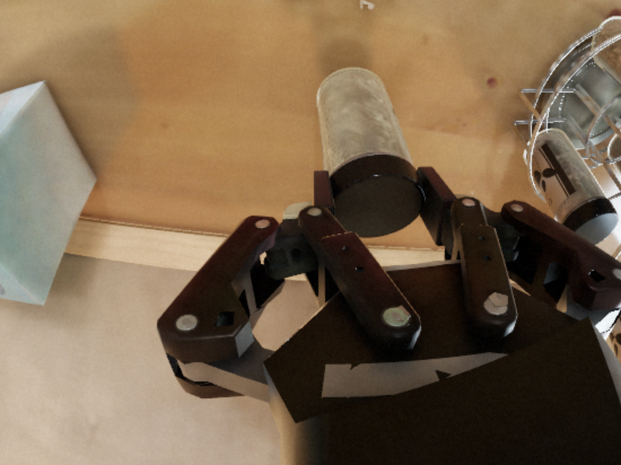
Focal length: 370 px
alignment move for the spice jar at <366, 122> in cm? Tell me briefly.
Move the gripper 0.3 cm left and 2.8 cm up.

how far to the light blue box at <28, 172> from the fingertips
In cm, please. Tell me briefly.
The fingertips are 23.7 cm from the light blue box at <28, 172>.

How far away does the spice jar at <366, 122> sit from the point where this was shot in cm? Tell me briefly.
It's 16.9 cm away.

